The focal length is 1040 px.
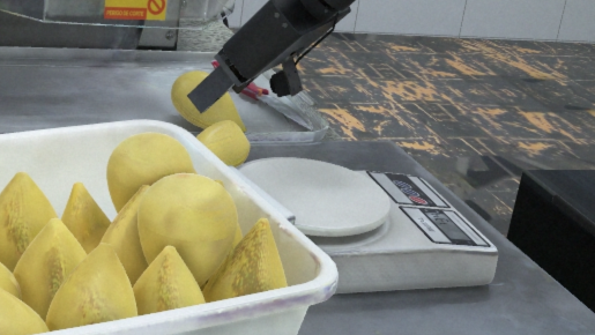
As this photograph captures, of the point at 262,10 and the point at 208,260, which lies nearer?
the point at 208,260

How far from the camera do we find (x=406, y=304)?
82.3 centimetres

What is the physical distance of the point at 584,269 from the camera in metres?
2.390

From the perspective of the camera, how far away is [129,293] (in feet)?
2.070

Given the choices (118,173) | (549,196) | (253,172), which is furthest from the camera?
(549,196)

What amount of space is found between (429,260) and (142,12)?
362 millimetres

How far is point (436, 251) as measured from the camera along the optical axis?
0.832 meters

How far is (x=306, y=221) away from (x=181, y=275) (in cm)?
17.2

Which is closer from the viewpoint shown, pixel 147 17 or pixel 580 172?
pixel 147 17

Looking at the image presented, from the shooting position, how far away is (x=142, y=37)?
50.69 inches

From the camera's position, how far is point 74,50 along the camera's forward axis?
125.5 cm

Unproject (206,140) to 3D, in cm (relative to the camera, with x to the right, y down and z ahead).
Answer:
(-8.5, -2.5, 96.7)

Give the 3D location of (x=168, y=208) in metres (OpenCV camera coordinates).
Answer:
(-0.082, 0.026, 0.658)

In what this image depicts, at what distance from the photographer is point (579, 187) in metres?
2.562

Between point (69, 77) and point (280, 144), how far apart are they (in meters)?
0.275

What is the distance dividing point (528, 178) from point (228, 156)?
5.694ft

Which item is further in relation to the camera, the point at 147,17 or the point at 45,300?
the point at 147,17

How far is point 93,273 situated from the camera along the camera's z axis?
619 mm

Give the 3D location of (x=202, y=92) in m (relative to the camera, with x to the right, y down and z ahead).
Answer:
(-0.095, -0.075, 1.043)

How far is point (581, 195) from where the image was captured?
2.514 m

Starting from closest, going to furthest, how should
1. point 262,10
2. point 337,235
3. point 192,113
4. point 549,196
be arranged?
point 337,235 → point 262,10 → point 192,113 → point 549,196

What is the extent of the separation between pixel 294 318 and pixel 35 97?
549mm

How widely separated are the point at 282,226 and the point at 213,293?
79mm
